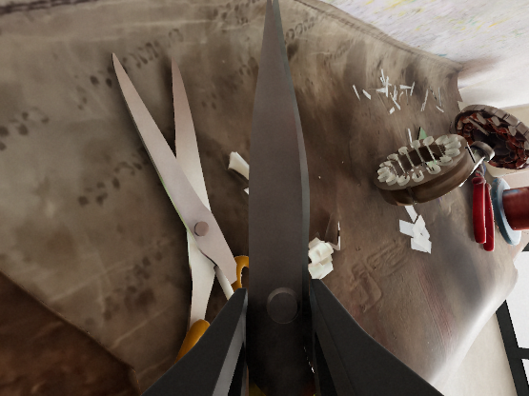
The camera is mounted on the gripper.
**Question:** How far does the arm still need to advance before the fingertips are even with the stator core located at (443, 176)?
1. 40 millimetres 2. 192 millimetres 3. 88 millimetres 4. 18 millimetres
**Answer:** 2

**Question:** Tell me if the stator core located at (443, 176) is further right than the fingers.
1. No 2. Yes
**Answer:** 2

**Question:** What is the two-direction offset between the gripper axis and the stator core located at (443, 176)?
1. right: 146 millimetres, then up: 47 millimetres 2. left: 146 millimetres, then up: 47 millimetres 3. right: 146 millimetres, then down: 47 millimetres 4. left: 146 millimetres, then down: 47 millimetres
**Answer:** 3

